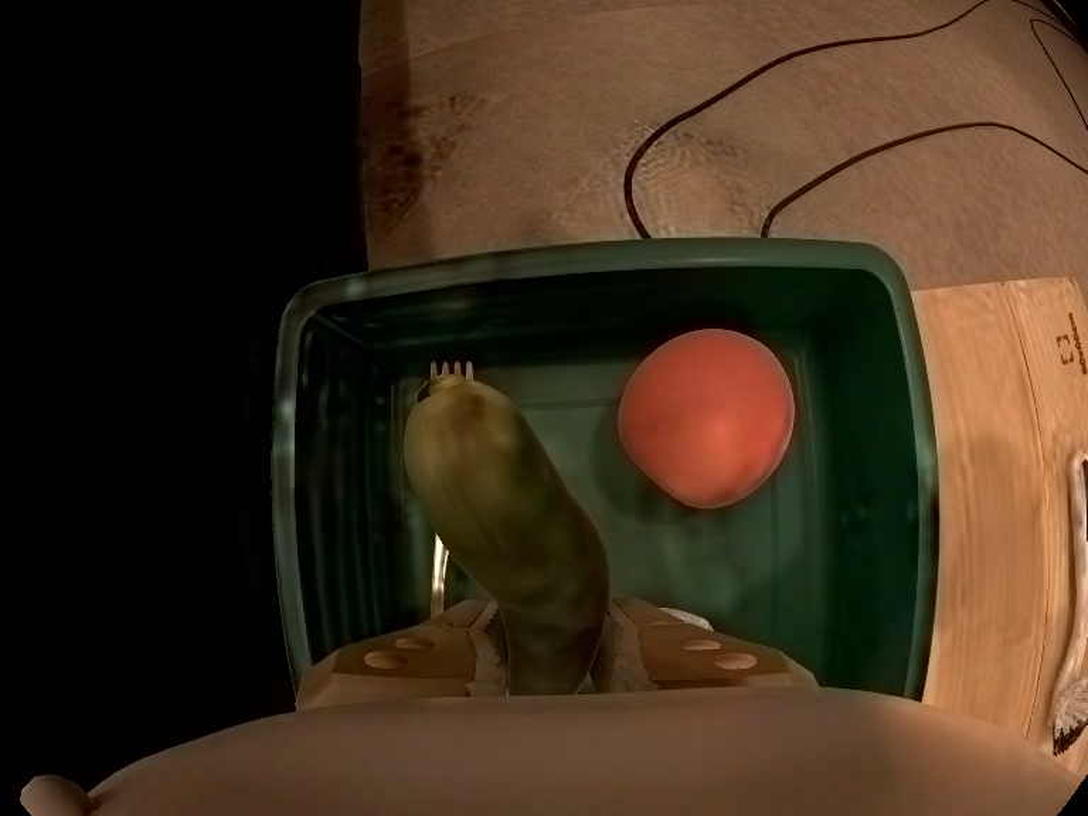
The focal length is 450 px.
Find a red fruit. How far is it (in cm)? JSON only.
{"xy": [696, 388], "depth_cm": 14.8}
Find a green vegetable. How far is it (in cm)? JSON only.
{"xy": [564, 567], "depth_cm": 9.4}
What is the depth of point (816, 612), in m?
0.189
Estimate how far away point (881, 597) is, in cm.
14.4
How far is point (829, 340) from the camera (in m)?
0.193
